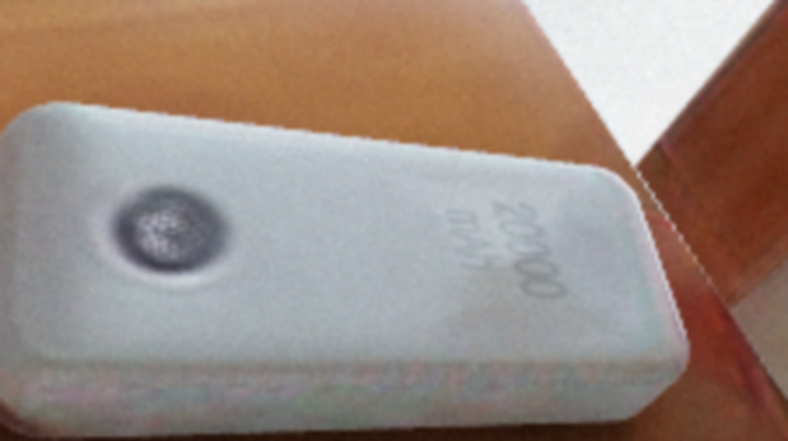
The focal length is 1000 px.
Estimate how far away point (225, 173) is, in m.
0.22
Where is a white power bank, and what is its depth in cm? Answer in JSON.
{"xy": [194, 320], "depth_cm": 19.3}
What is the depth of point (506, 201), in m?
0.25
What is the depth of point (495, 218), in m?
0.24
